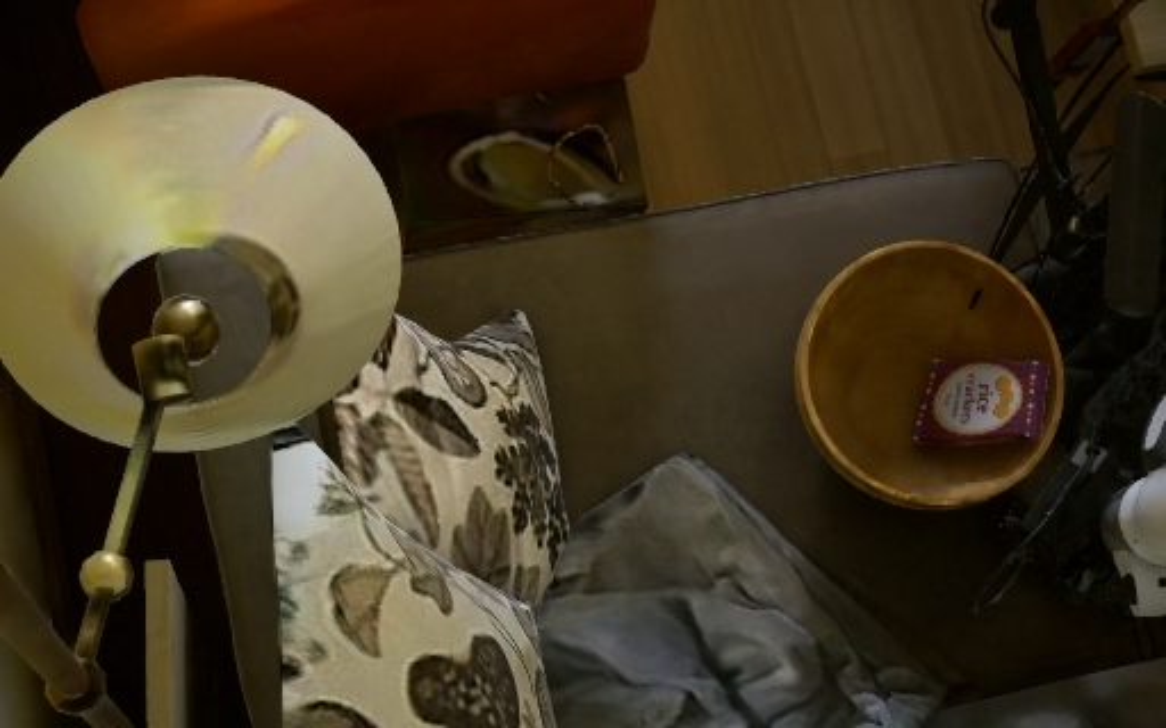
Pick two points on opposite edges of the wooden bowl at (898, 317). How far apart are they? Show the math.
Actual size ~ 28.2 cm
Opposite edges: (929, 241), (929, 509)
Size in the image = 509 - 241 = 268 px
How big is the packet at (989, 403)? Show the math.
Actual size ~ 13.5 cm
Opposite edges: (920, 399), (1045, 407)
Size in the image = sqrt((1045 - 920)**2 + (407 - 399)**2) = 125 px
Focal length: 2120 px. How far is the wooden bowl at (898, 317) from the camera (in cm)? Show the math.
Distance from the camera = focal length * actual size / size in the image = 2120 * 28.2 / 268 = 223.1 cm
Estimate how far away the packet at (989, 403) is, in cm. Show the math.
Distance from the camera = focal length * actual size / size in the image = 2120 * 13.5 / 125 = 229.0 cm
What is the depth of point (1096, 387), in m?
2.280
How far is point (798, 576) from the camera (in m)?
2.190
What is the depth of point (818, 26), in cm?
288.3
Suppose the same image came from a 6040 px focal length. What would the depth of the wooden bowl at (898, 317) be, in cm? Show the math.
Distance from the camera = focal length * actual size / size in the image = 6040 * 28.2 / 268 = 635.6 cm
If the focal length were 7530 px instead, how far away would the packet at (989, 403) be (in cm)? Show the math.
Distance from the camera = focal length * actual size / size in the image = 7530 * 13.5 / 125 = 813.2 cm
